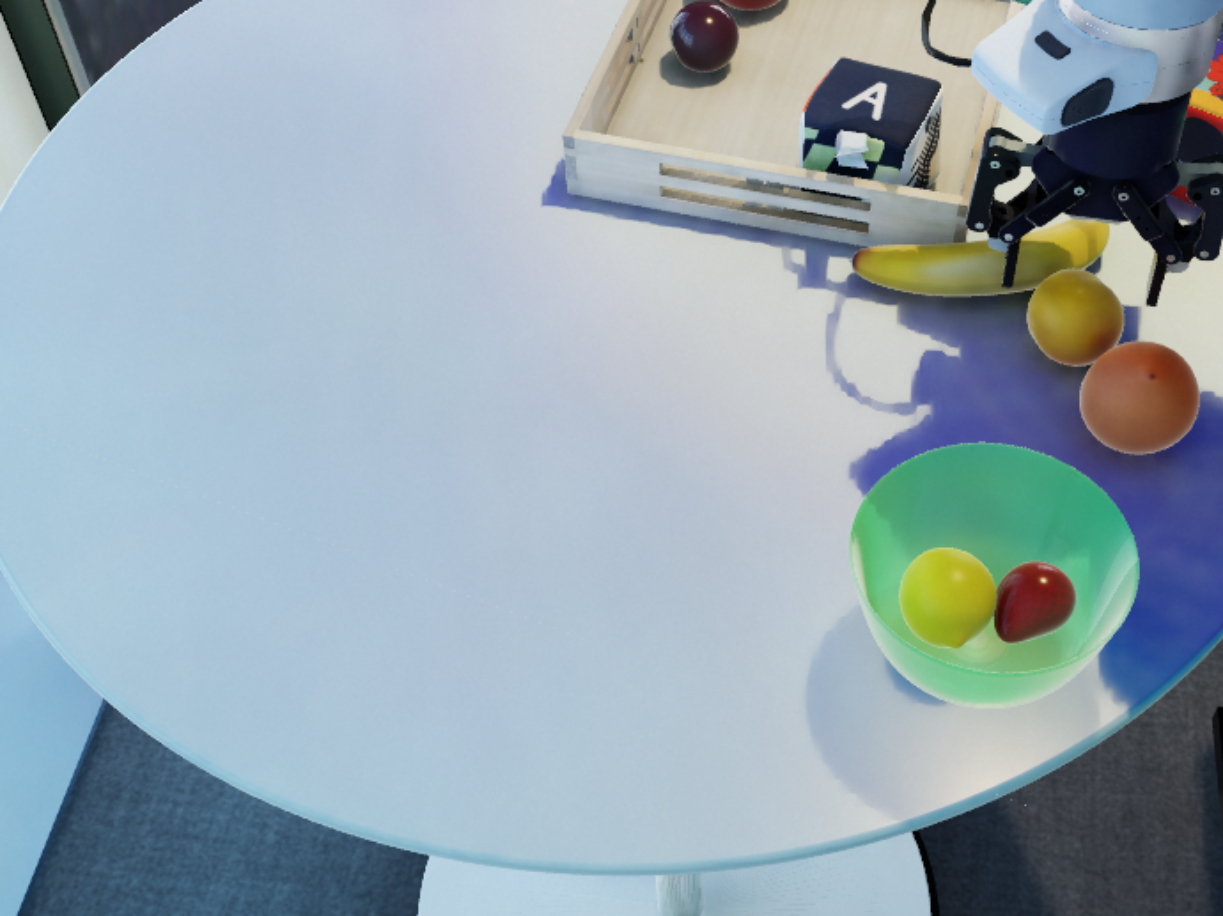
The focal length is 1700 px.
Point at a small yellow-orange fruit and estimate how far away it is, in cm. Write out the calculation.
Location: (1082, 309)
Edge pixels: (1042, 350), (1107, 285)
Span in the image = √((1107 - 1042)² + (350 - 285)²) = 92 px
Actual span ≈ 5.7 cm
Depth = focal length × actual span / span in the image = 1700 × 5.7 / 92 = 105.3 cm
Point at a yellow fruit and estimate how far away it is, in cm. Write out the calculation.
Location: (942, 596)
Edge pixels: (947, 547), (947, 648)
Span in the image = 648 - 547 = 101 px
Actual span ≈ 5.5 cm
Depth = focal length × actual span / span in the image = 1700 × 5.5 / 101 = 92.6 cm
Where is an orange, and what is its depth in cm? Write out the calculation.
Location: (1140, 406)
Edge pixels: (1079, 396), (1199, 396)
Span in the image = 1199 - 1079 = 120 px
Actual span ≈ 6.9 cm
Depth = focal length × actual span / span in the image = 1700 × 6.9 / 120 = 97.8 cm
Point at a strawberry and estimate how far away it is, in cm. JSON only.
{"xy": [1048, 596], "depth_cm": 92.0}
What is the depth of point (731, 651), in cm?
95.7
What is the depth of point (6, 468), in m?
1.039
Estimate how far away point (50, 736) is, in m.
2.129
